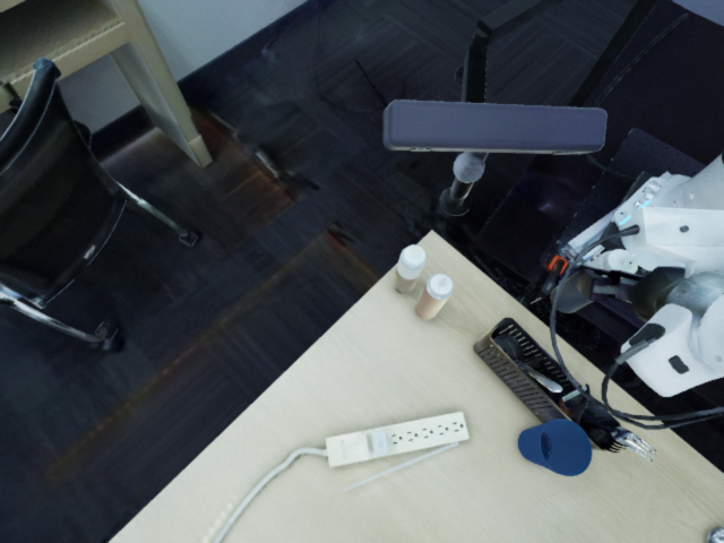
<question>in the picture how much farther away the chair near x=69, y=196 is than the fork near x=622, y=436
A) 0.348 m B) 0.155 m C) 0.232 m D) 0.522 m</question>
<answer>A</answer>
<question>Range to the dark blue cup near x=548, y=448?
A) 1.148 m B) 0.491 m C) 1.754 m D) 0.751 m</question>
<answer>D</answer>
<question>Range to the white power cord near x=218, y=537?
A) 0.375 m B) 0.678 m</question>
<answer>B</answer>
<question>Tell me: the point at x=80, y=225 or the white capped bottle near x=399, y=281, which is nearer the camera?
A) the point at x=80, y=225 B) the white capped bottle near x=399, y=281</question>
<answer>B</answer>
<question>Could you estimate how far the white power strip near x=360, y=441 is from the camera?
A) 1.556 m B) 0.154 m C) 0.332 m D) 0.719 m</question>
<answer>D</answer>
<question>Where along the depth axis is the point at x=327, y=514, counting from the camera?
A) 1.105 m B) 0.705 m</question>
<answer>B</answer>
<question>Next, the distance between the white power strip near x=360, y=441 and the point at x=644, y=17.
A) 1.313 m B) 0.931 m</question>
<answer>B</answer>
<question>Between the dark blue cup near x=548, y=448 and the white capped bottle near x=399, y=281, how far is it?
A) 0.250 m B) 0.152 m C) 0.678 m D) 0.412 m</question>
<answer>D</answer>
